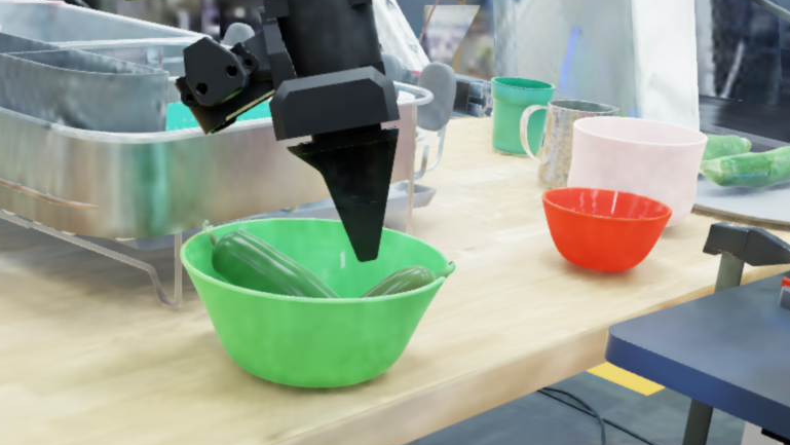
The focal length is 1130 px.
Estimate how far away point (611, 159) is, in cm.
102.4
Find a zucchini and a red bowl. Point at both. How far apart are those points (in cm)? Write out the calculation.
Zucchini: pixel (753, 164), depth: about 125.0 cm
Red bowl: pixel (608, 244), depth: about 90.4 cm
Gap across the image: about 23.7 cm
Depth gap = 125.0 - 90.4 = 34.6 cm
Distance = sqrt(gap across the image^2 + depth gap^2) = sqrt(23.7^2 + 34.6^2) = 41.9 cm
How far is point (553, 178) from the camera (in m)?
1.187
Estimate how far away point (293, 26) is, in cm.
60.2
